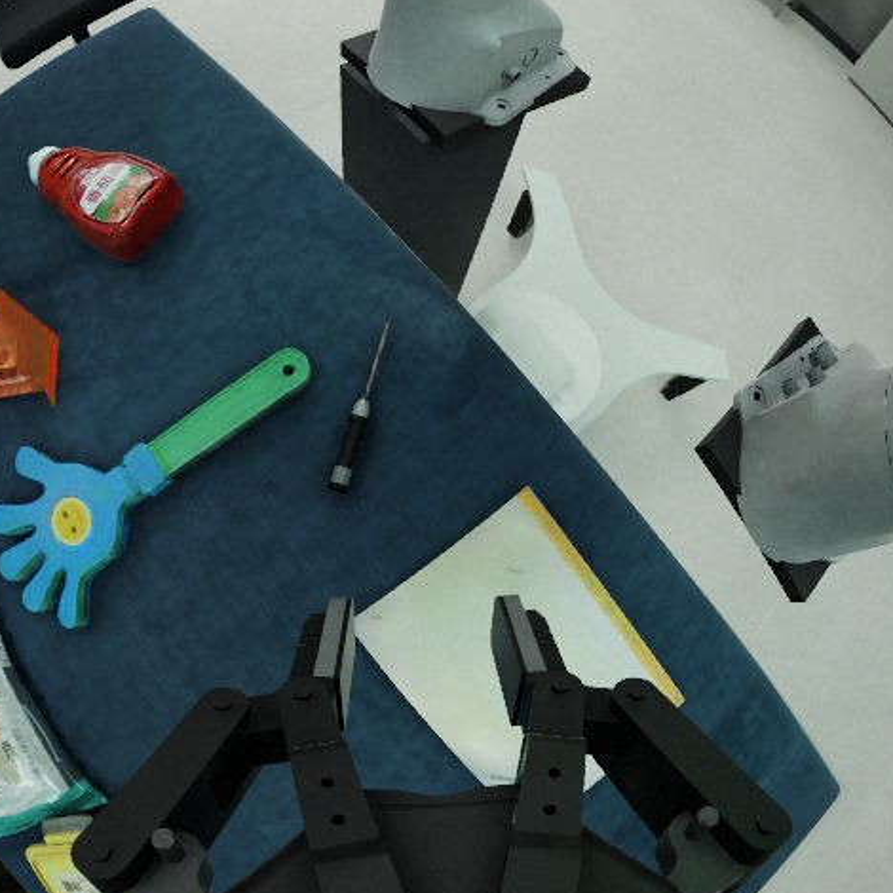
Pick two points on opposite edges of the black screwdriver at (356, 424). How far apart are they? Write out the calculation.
True span ~ 12.6 cm
Edge pixels: (336, 493), (388, 319)
Apparent span = sqrt((388 - 336)**2 + (493 - 319)**2) = 182 px
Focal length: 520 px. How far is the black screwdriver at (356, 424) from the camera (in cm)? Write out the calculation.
Depth = focal length * true span / apparent span = 520 * 12.6 / 182 = 36.0 cm
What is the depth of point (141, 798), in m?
0.07
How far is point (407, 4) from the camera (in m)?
0.34
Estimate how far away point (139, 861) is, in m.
0.06
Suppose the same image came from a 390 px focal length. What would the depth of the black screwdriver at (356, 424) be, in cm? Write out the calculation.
Depth = focal length * true span / apparent span = 390 * 12.6 / 182 = 27.0 cm
